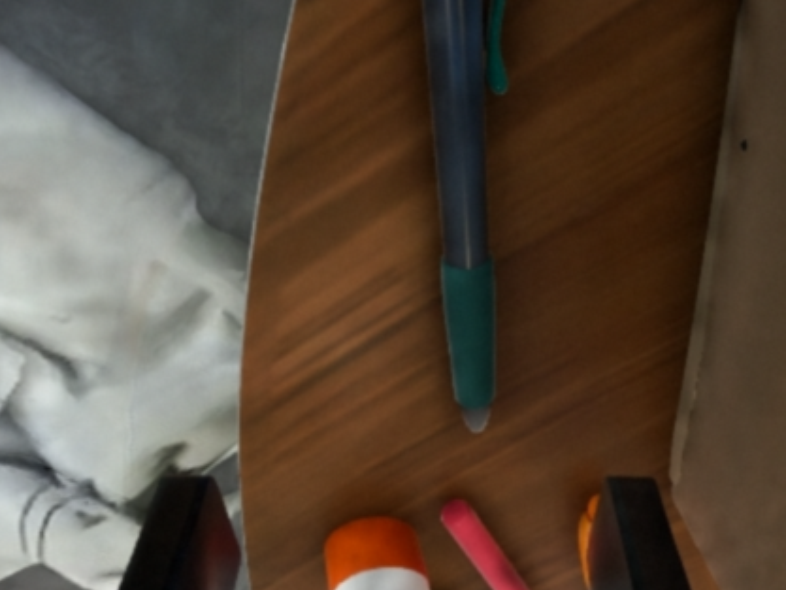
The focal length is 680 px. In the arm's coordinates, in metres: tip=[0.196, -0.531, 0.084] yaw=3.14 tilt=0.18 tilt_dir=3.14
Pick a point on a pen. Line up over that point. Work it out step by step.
Pen: at (462, 129)
Where the gripper would land: (369, 299)
Offset right in the picture ≈ 0.017 m
Offset up in the picture ≈ 0.039 m
Picture right, in the arm's axes = (cos(yaw), sin(yaw)) = (cos(3.14), sin(3.14)) = (-1.000, 0.002)
Picture up, in the arm's axes = (-sin(yaw), cos(yaw)) = (-0.002, -1.000)
Move = offset right × picture right + offset up × picture up = 0.017 × (-1.000, 0.002) + 0.039 × (-0.002, -1.000) = (-0.017, -0.039) m
Goal = tip + move = (0.196, -0.531) + (-0.017, -0.039) = (0.179, -0.570) m
Distance to move = √((-0.017)² + (-0.039)²) = 0.043 m
Lined up before moving (within 0.02 m)? 0.043 ≥ 0.02, so no
